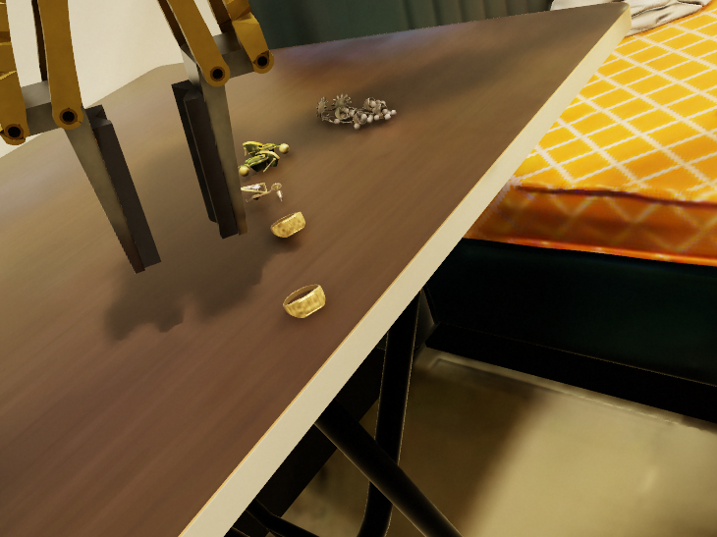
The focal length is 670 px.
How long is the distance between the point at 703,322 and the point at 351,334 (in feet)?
2.394

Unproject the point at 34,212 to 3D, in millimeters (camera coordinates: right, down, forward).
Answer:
(-264, -46, 544)

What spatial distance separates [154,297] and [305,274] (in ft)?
0.295

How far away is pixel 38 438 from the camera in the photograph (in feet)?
0.945

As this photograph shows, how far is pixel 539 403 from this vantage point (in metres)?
1.180

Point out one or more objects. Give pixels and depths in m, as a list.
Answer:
- gold ring (309, 302): 0.295 m
- silver earring (360, 118): 0.460 m

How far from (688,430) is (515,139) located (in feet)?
2.821

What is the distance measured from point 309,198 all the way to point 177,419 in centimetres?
16.9

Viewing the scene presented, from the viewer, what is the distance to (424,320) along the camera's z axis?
1.172 meters

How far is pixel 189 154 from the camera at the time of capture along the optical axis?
0.535 metres

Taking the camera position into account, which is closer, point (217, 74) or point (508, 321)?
point (217, 74)

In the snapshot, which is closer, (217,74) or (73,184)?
(217,74)

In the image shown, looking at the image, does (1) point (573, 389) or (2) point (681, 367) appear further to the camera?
(1) point (573, 389)

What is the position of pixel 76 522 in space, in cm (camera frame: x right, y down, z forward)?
(-10.1, 9.1, 23.9)

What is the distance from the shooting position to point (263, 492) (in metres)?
1.123

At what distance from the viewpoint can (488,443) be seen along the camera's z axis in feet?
3.762

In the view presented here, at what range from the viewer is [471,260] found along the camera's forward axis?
41.30 inches

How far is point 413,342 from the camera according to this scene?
505 mm
